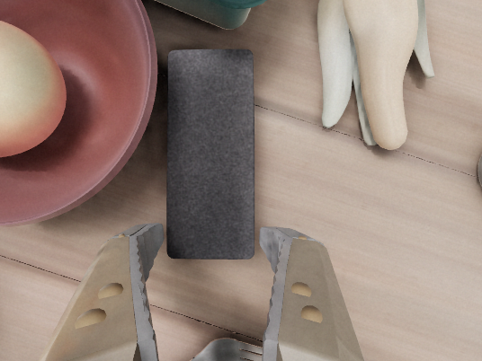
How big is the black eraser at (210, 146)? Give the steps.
True size ≈ 12.2 cm
Edges: (210, 49), (210, 259)
Apparent size = 259 - 49 = 210 px
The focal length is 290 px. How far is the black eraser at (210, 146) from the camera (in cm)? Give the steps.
Depth = focal length · true size / apparent size = 290 · 12.2 / 210 = 16.8 cm
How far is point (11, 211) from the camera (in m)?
0.140
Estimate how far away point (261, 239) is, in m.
0.154
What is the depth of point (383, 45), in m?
0.166
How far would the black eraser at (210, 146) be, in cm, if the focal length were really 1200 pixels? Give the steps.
Depth = focal length · true size / apparent size = 1200 · 12.2 / 210 = 69.7 cm
